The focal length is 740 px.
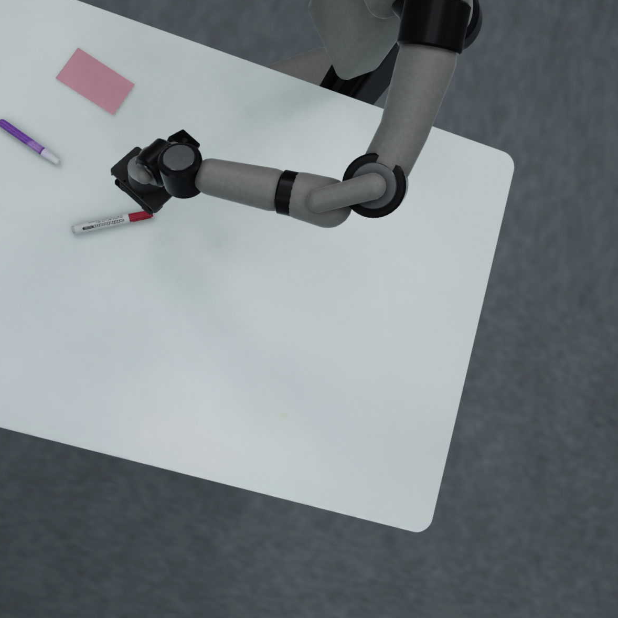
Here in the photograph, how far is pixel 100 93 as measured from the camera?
1.392 meters

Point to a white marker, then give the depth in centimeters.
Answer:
(124,217), 136.4 centimeters

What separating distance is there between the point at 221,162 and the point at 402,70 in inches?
11.09

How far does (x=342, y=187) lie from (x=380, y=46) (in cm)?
43.0

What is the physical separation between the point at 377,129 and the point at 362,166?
2.25 inches

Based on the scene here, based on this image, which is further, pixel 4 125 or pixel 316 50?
pixel 316 50

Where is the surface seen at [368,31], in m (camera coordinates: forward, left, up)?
(1.229, -0.099, 0.461)

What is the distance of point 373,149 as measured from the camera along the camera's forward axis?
1007 mm

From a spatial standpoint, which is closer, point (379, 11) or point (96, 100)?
point (379, 11)

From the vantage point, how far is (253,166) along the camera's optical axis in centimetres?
105.5

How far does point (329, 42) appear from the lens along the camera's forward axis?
138.1 centimetres

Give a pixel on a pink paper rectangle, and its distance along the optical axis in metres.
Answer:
(107,83), 1.397 metres

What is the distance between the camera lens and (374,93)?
174.8 cm

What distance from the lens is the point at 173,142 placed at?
112.8cm

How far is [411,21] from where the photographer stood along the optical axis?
955 millimetres

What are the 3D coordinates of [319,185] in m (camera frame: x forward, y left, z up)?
(1.027, -0.014, 0.171)

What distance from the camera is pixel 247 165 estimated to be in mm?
1057

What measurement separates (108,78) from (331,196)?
0.637 m
